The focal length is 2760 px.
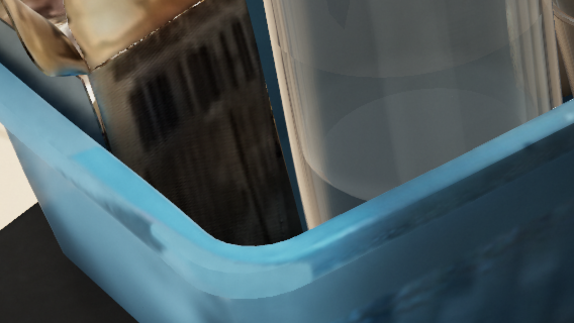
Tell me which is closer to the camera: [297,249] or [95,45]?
[297,249]

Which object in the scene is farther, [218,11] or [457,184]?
[218,11]

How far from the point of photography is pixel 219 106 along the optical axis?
57.1 centimetres

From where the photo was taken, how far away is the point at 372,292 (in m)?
0.534

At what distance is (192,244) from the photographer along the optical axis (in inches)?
20.25

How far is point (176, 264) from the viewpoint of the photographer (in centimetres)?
51.6

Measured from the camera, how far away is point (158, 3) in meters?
0.553

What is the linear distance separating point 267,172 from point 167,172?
27 millimetres

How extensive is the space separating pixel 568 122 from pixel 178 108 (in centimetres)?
8.3

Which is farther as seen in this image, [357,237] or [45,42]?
[45,42]

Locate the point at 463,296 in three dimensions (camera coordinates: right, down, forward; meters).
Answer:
(0.035, 0.027, 0.553)

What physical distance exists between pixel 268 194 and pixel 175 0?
57mm

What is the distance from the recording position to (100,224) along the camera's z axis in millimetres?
583

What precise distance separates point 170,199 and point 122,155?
19mm

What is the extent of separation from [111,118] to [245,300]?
0.054m

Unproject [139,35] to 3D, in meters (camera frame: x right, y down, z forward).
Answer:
(-0.029, -0.025, 0.550)

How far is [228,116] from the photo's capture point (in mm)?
574

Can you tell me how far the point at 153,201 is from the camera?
0.527m

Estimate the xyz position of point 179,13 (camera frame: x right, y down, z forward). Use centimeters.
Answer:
(-2.2, -3.0, 55.3)

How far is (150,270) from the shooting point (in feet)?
1.867
